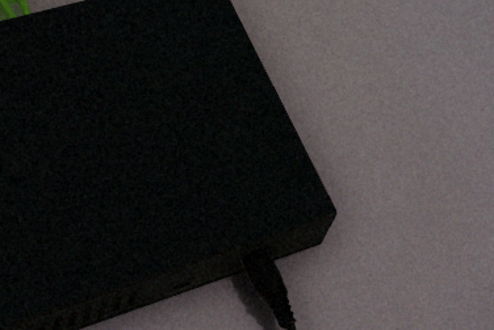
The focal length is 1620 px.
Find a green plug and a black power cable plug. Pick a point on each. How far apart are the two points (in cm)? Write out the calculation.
Green plug: at (8, 0), depth ≈ 53.9 cm
Black power cable plug: at (266, 288), depth ≈ 52.0 cm
Gap in the image plane ≈ 12.8 cm
Depth gap = 53.9 - 52.0 = 1.9 cm
Distance = √(gap in the image plane² + depth gap²) = √(12.8² + 1.9²) = 12.9 cm
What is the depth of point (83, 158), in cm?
51.3
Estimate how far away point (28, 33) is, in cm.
52.9
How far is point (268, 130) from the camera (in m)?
0.542
